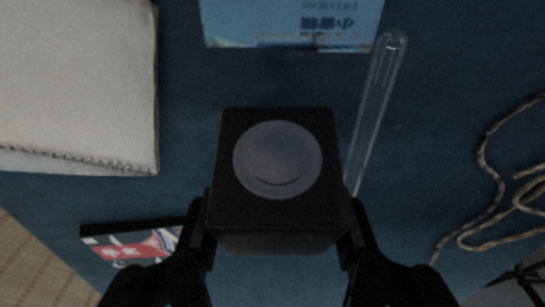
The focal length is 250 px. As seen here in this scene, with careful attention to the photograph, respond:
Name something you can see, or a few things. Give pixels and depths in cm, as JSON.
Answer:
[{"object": "small speaker", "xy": [287, 186], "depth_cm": 11.0}, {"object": "glass test tube", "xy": [380, 92], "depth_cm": 17.4}]

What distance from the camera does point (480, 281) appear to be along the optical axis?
431 millimetres

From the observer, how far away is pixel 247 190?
0.109m

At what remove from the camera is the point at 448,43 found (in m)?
0.171

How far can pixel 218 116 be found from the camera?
211 millimetres

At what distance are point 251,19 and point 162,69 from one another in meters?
0.114

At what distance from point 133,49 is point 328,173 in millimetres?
149

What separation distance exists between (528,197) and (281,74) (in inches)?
12.01

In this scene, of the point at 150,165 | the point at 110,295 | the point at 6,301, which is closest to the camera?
the point at 110,295

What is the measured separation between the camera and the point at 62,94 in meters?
0.179

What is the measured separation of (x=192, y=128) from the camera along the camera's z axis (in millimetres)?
219

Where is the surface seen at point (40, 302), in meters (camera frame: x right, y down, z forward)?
(-0.537, 0.344, 0.577)

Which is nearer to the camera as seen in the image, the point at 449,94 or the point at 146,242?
the point at 449,94

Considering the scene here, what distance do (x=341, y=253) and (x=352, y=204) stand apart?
0.025 metres

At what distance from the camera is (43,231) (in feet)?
1.076

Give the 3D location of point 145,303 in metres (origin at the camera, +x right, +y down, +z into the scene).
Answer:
(-0.050, 0.059, 0.098)

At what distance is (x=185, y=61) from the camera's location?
0.590 feet

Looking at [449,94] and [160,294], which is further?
[449,94]
